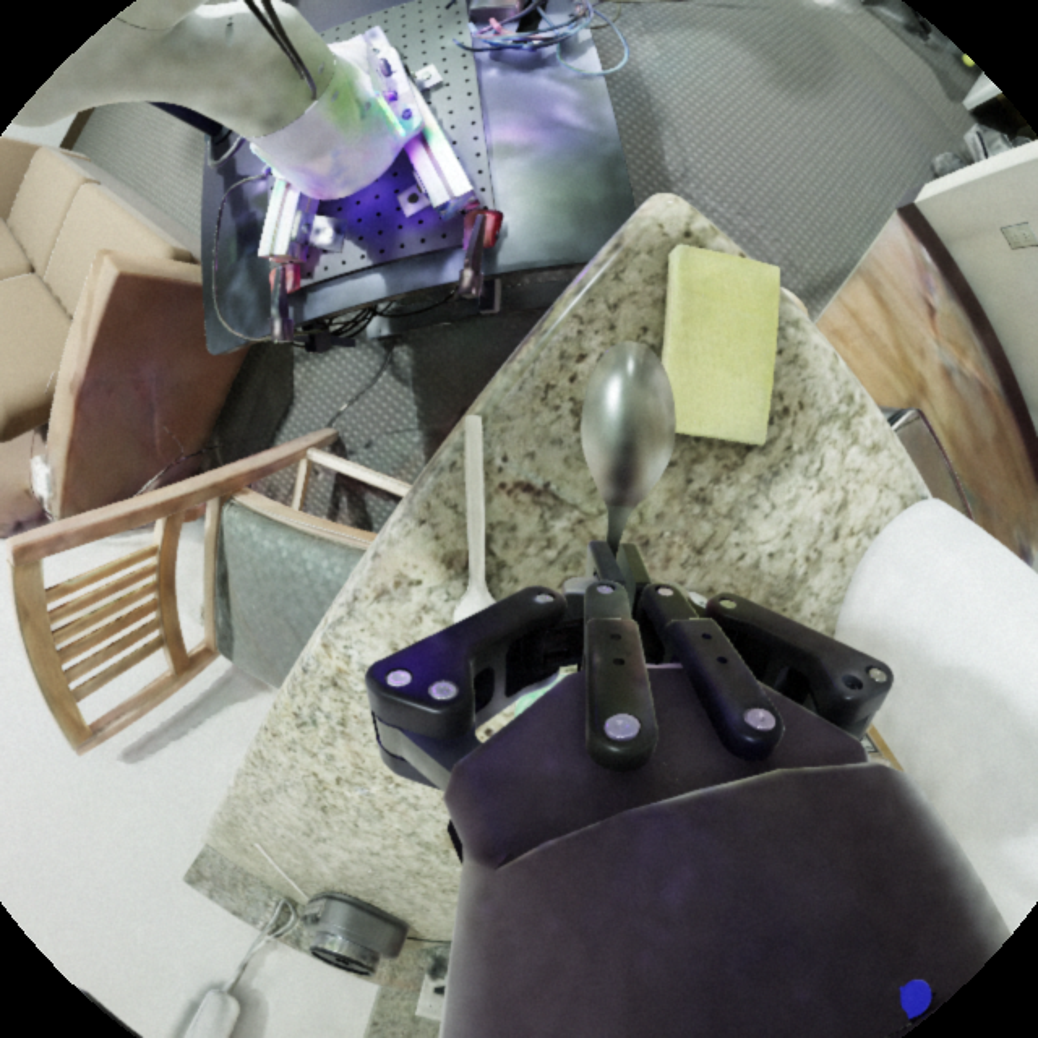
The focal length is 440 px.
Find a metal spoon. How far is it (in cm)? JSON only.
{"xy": [620, 419], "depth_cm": 13.5}
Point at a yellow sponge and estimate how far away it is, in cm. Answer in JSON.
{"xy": [737, 357], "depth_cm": 22.8}
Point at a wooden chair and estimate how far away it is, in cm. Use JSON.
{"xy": [284, 600], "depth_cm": 72.3}
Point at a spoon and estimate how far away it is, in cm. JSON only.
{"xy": [474, 506], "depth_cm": 29.1}
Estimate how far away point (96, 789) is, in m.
0.47
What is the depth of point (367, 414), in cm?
125.7
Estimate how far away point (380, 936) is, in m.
0.48
